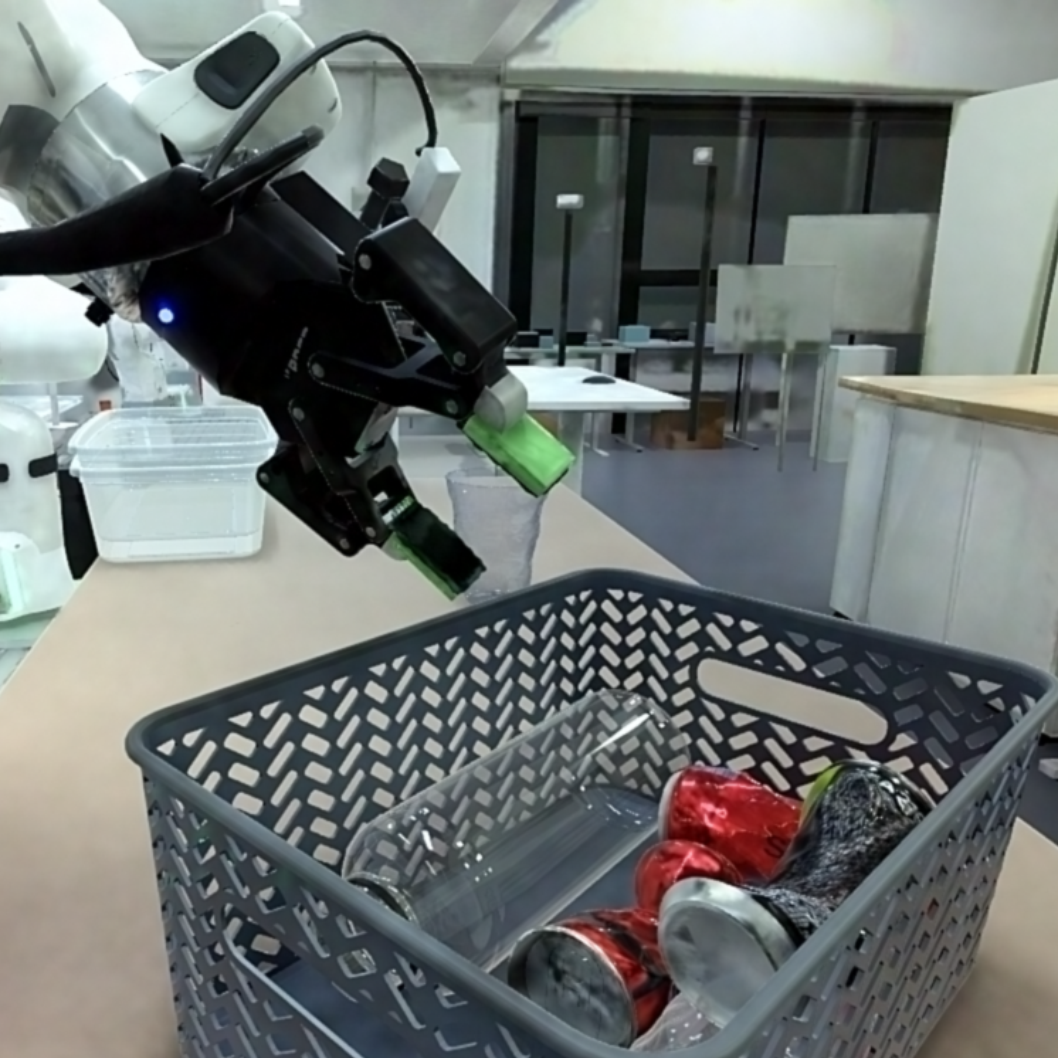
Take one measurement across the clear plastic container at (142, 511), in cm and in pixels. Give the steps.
True size: about 17.7 cm
Edges: (88, 508), (263, 515)
Apparent size = sqrt((263 - 88)^2 + (515 - 508)^2) = 175 px
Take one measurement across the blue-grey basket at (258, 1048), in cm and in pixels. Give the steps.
True size: about 30.5 cm
Edges: (149, 828), (1012, 828)
Apparent size = 1012 - 149 = 863 px
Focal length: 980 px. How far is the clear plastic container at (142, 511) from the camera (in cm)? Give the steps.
Depth = focal length * true size / apparent size = 980 * 17.7 / 175 = 99.1 cm
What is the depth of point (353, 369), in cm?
35.9
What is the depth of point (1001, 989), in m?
0.400
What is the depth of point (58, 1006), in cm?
39.2
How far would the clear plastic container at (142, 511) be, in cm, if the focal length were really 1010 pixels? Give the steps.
Depth = focal length * true size / apparent size = 1010 * 17.7 / 175 = 102.2 cm
